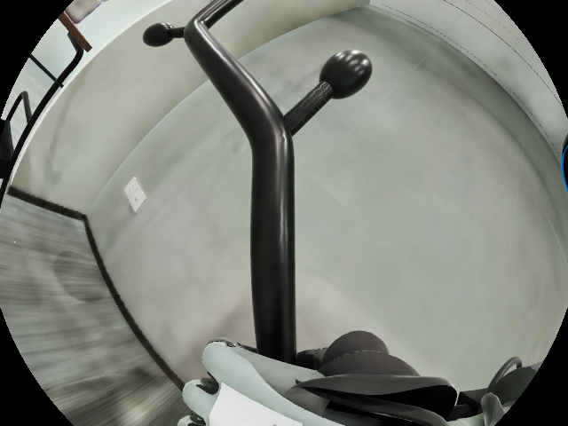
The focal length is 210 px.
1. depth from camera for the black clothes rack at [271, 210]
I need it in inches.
about 3.6 inches
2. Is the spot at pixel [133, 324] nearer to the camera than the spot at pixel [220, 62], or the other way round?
the spot at pixel [220, 62]
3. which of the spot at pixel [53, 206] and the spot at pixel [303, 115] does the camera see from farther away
the spot at pixel [53, 206]
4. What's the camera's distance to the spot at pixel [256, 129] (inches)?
about 3.8 inches
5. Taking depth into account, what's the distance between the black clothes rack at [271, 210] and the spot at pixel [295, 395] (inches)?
about 2.8 inches
